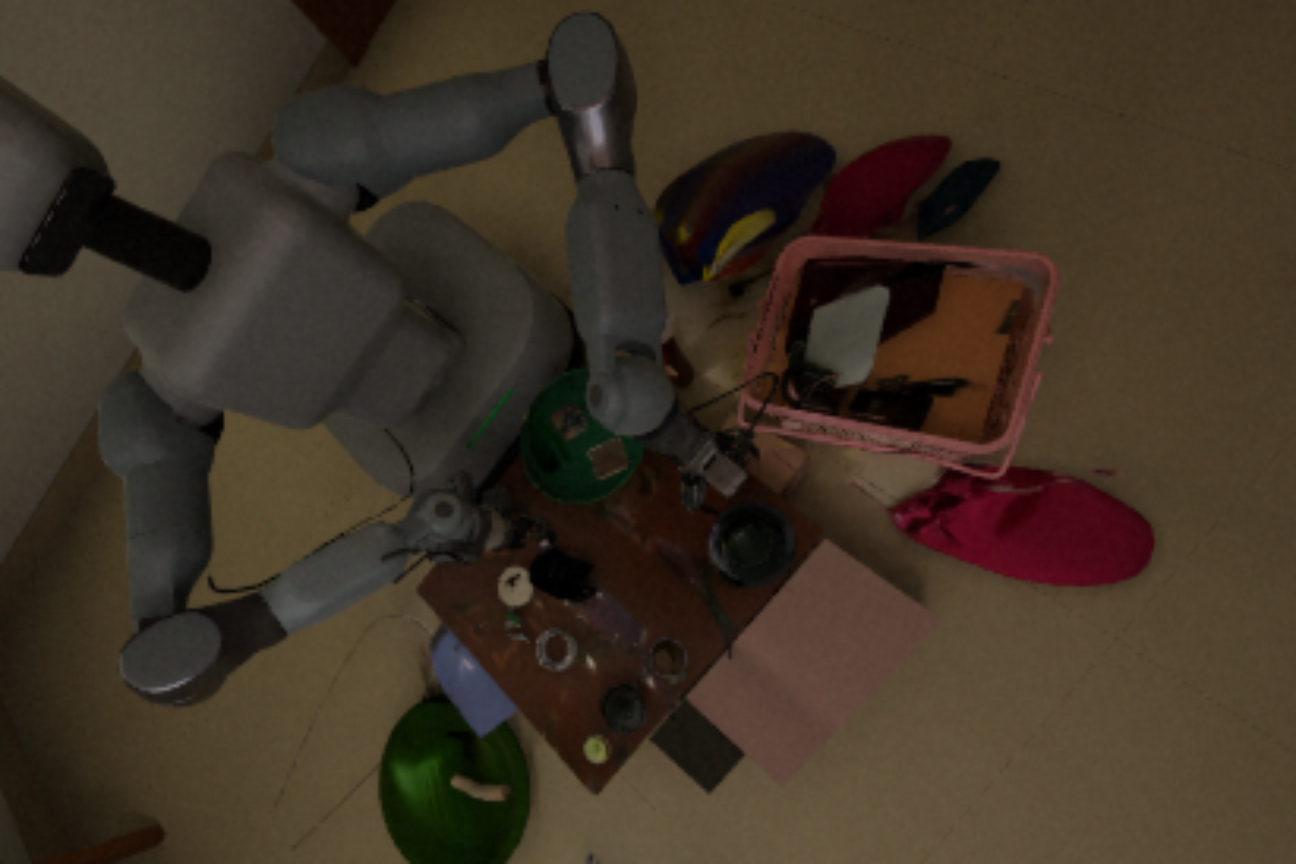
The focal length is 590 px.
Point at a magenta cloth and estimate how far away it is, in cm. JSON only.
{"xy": [991, 515], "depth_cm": 105.5}
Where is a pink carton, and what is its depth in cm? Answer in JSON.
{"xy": [805, 657], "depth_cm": 100.3}
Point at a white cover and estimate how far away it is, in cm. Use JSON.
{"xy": [852, 354], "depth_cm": 96.6}
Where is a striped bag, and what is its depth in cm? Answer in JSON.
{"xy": [717, 203], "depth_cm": 121.4}
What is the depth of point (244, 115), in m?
1.766
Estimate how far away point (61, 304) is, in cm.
174.5
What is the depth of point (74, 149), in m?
0.530
